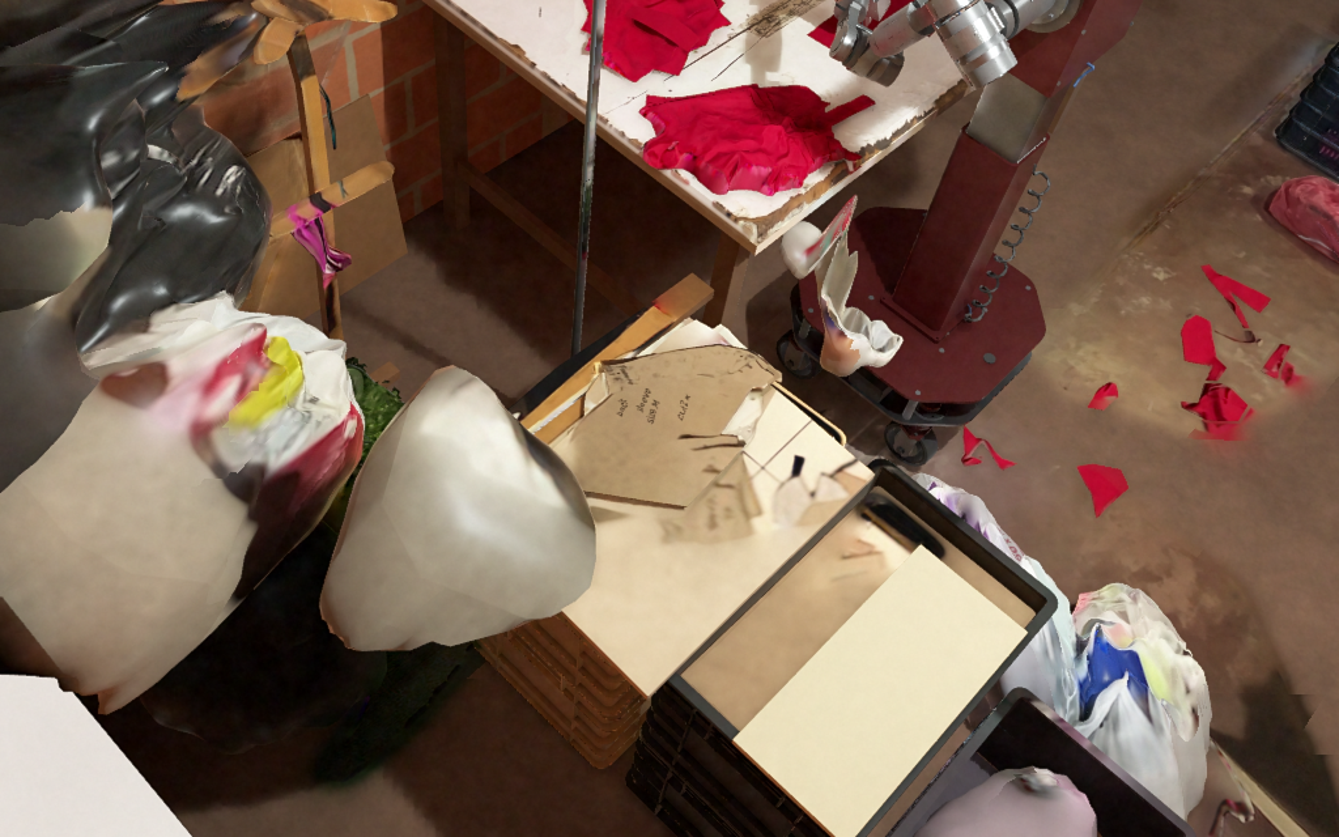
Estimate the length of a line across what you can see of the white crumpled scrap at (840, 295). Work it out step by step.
Physical span ≈ 29.5 cm
Endpoints: (820, 231), (863, 364)
Span in pixels = √((863 - 820)² + (364 - 231)²) = 140 px
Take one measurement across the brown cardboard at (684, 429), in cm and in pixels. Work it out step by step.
Physical span ≈ 25.8 cm
Endpoints: (608, 389), (734, 456)
Span in pixels = √((734 - 608)² + (456 - 389)²) = 143 px
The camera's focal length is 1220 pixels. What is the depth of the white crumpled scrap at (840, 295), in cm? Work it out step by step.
Depth = focal length · physical span / span in pixels = 1220 · 29.5 / 140 = 257.1 cm
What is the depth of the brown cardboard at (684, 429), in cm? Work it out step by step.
Depth = focal length · physical span / span in pixels = 1220 · 25.8 / 143 = 220.1 cm
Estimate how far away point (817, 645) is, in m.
2.056
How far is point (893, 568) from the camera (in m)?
2.152
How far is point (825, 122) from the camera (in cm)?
241.3
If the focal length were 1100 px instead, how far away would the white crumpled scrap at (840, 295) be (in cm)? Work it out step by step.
Depth = focal length · physical span / span in pixels = 1100 · 29.5 / 140 = 231.8 cm
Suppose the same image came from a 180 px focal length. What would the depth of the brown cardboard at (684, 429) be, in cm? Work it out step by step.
Depth = focal length · physical span / span in pixels = 180 · 25.8 / 143 = 32.5 cm
